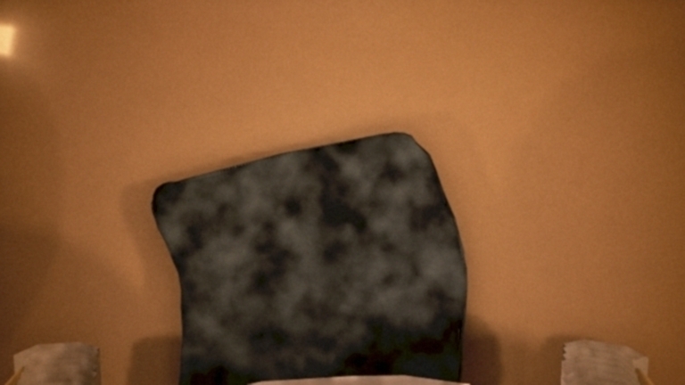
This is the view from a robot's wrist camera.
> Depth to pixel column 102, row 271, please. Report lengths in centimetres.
20.6
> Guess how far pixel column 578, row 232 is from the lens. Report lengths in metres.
0.196
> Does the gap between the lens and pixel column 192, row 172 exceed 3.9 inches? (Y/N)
Y
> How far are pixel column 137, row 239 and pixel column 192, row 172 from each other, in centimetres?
2.4
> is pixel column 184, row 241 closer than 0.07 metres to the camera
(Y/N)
N
